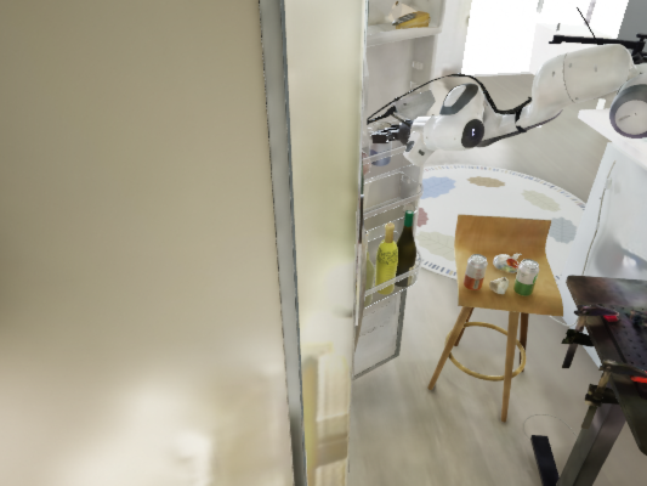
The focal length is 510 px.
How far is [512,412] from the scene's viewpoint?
6.913 ft

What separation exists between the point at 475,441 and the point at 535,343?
26.15 inches

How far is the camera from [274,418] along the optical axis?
2.182 ft

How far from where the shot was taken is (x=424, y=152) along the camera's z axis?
1.350 m

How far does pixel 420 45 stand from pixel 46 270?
1248mm

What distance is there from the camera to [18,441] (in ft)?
2.059

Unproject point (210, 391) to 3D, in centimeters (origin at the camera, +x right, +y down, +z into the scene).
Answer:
(-13.7, 18.0, 62.0)

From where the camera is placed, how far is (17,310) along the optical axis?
513mm

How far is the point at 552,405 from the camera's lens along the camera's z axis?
2136mm

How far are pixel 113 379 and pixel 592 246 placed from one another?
2.239 m

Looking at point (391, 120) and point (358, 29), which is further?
point (391, 120)

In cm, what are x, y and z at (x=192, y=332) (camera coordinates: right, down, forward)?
(-14.4, 9.8, 56.0)

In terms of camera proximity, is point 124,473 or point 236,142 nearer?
point 236,142

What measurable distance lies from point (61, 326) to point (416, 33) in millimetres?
1124

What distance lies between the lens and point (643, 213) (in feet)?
6.467

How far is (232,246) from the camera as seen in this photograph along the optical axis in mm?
502

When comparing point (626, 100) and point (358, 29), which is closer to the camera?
point (358, 29)

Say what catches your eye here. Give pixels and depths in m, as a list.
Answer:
- yellow bottle (386, 264): 1.651 m
- wooden chair (503, 241): 2.042 m
- refrigerator (316, 187): 0.464 m
